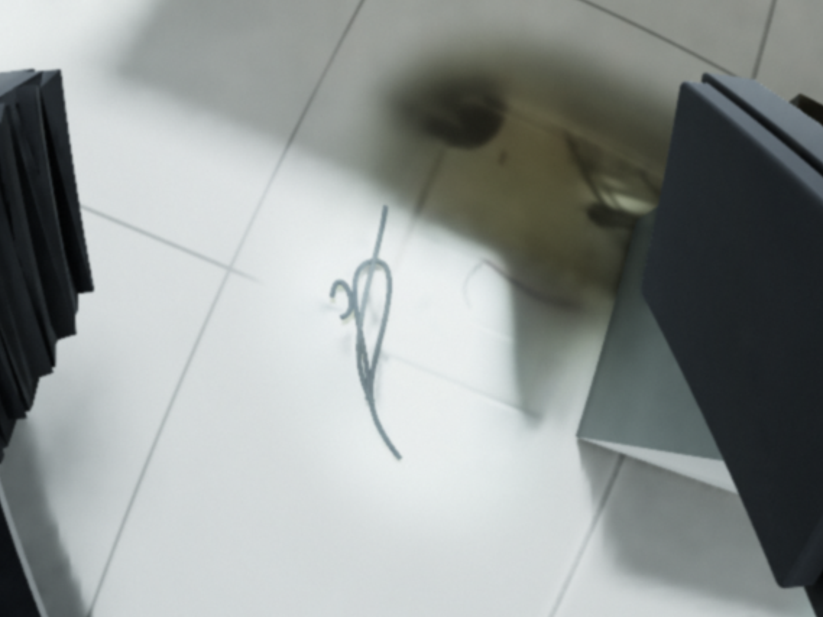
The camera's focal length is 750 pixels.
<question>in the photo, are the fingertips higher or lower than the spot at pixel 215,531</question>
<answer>higher</answer>
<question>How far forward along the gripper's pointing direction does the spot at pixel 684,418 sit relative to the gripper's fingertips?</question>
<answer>25.4 cm</answer>
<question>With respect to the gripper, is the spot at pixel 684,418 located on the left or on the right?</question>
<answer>right</answer>
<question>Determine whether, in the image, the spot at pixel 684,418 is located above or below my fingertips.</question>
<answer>below</answer>
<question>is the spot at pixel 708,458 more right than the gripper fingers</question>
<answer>yes</answer>
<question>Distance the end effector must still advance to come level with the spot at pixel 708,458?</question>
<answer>20.4 cm</answer>
